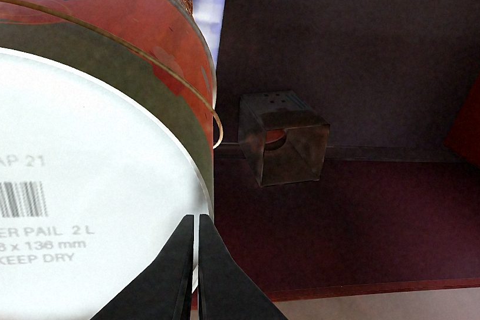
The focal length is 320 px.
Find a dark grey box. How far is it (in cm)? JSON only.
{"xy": [305, 126], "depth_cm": 107.3}
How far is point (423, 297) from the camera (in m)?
0.874
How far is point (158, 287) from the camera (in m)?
0.062
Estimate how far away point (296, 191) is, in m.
1.229
